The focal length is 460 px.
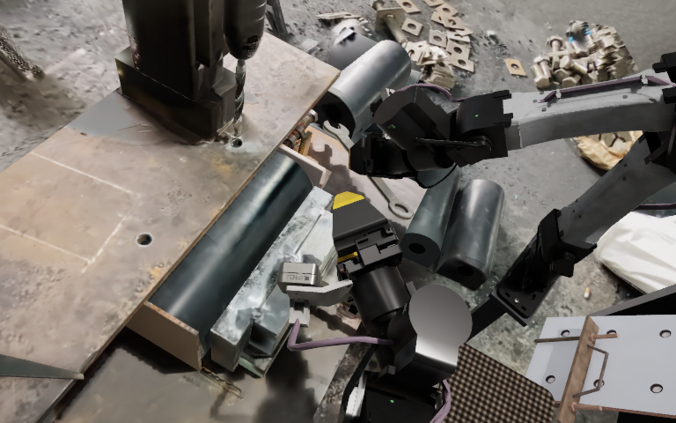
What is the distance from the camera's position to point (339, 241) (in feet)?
1.552

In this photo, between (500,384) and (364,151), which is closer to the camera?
(364,151)

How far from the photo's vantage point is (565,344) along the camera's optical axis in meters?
1.218

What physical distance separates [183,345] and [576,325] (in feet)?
3.542

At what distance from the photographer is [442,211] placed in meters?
1.305

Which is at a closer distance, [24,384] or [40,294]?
[24,384]

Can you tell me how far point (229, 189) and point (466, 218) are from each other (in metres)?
0.877

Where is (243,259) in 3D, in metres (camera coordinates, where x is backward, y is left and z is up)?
(-0.631, 0.130, -0.066)

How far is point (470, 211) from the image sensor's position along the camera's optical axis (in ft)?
4.403

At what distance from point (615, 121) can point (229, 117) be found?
510mm

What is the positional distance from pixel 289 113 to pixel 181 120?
0.167 metres

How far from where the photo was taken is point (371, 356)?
16.34 inches

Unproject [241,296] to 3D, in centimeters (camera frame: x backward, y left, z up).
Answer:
(-59.5, 12.5, -11.0)

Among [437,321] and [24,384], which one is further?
[24,384]

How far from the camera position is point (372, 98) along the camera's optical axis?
1207 millimetres

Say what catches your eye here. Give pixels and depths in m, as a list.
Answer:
- flat brown bar (575,390): 1.066 m
- dark drill stand (165,37): 0.549 m
- brown plate (157,331): 0.596 m
- silver wrench (394,210): 0.706 m

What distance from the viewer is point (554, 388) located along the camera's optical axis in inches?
44.68

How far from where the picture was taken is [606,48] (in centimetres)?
216.3
